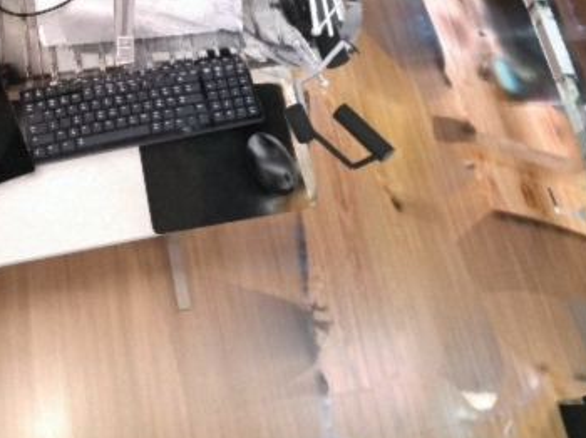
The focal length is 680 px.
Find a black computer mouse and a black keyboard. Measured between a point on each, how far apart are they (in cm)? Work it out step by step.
Black computer mouse: at (275, 159), depth ≈ 108.9 cm
Black keyboard: at (114, 117), depth ≈ 110.2 cm
Offset in the image plane ≈ 26.8 cm
Depth offset = 110.2 - 108.9 = 1.3 cm
Distance = √(offset in the image plane² + depth offset²) = √(26.8² + 1.3²) = 26.8 cm
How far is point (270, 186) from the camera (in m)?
1.092
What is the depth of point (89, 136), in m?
1.080
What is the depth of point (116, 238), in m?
1.043
